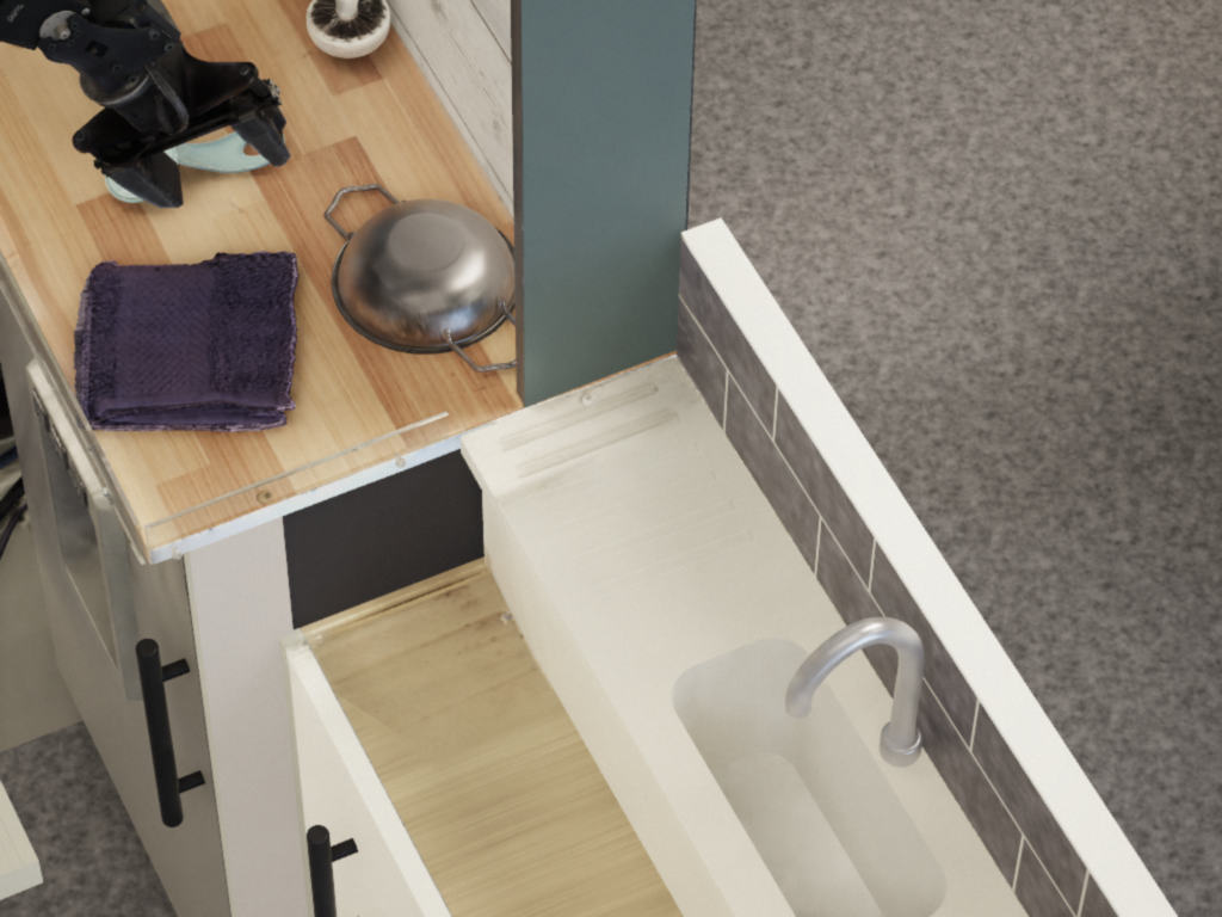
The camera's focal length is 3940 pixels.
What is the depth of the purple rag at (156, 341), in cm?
198.8
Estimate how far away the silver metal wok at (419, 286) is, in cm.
210.8
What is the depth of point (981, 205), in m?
2.850
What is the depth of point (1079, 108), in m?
2.908
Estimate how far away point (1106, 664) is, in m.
2.612
